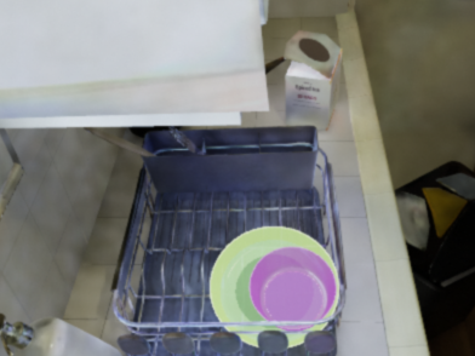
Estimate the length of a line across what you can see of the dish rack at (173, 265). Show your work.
Real size: about 32.9 cm
Opposite edges: (111, 286), (343, 267)
Size in the image = sqrt((343 - 111)^2 + (286 - 267)^2) = 233 px
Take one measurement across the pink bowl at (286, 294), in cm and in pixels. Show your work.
Real size: about 12.1 cm
Opposite edges: (249, 283), (336, 283)
Size in the image = 336 - 249 = 87 px
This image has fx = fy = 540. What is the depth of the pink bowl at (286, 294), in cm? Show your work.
Distance = focal length * real size / size in the image = 540 * 12.1 / 87 = 75.1 cm
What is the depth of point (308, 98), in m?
1.133
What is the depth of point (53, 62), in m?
0.438
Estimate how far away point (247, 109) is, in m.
0.459
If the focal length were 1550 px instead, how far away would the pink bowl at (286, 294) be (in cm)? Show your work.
Distance = focal length * real size / size in the image = 1550 * 12.1 / 87 = 215.6 cm
